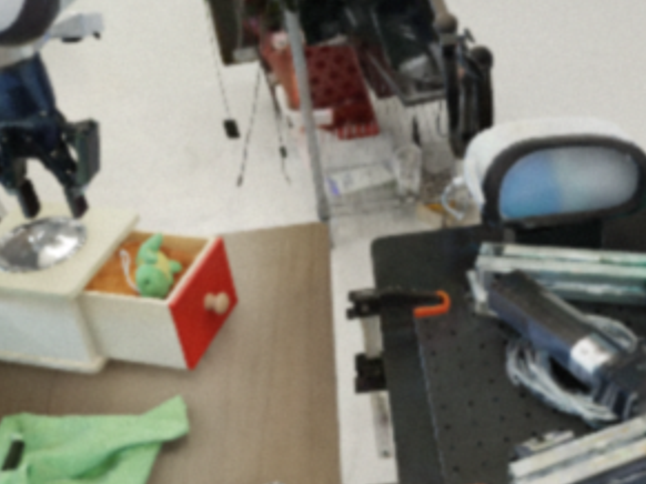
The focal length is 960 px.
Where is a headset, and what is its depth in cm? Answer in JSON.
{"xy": [607, 167], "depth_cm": 100.7}
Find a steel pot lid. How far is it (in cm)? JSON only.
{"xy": [18, 245], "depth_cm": 101.1}
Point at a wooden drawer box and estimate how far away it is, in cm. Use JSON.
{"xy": [5, 305], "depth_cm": 98.6}
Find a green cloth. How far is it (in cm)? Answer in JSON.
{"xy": [61, 471], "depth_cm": 87.8}
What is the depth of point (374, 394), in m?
1.084
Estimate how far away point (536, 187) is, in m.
1.003
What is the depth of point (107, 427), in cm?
89.1
